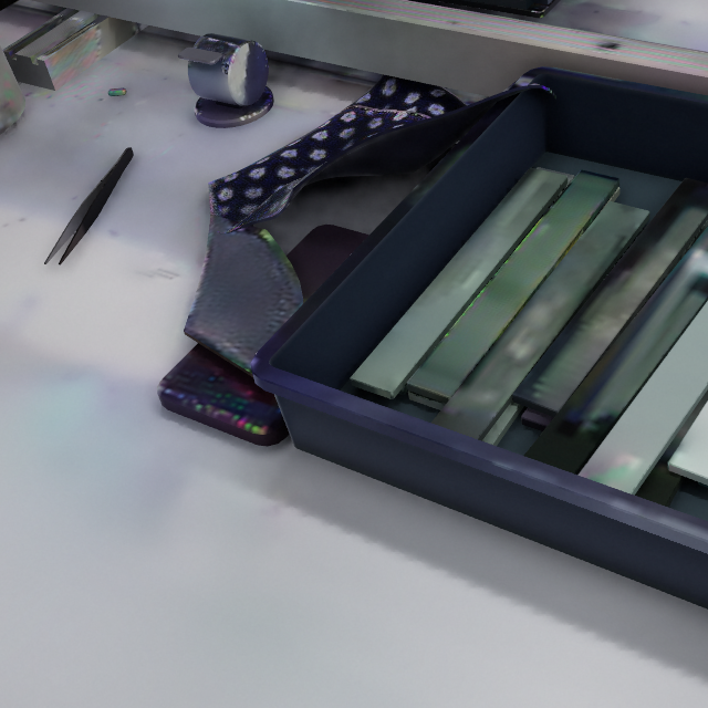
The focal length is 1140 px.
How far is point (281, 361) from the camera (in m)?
0.51
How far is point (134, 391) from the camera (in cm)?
57.6
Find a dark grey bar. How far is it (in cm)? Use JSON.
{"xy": [563, 371], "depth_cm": 53.1}
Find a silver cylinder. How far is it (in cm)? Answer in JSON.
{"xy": [241, 83], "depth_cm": 74.3}
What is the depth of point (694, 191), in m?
0.62
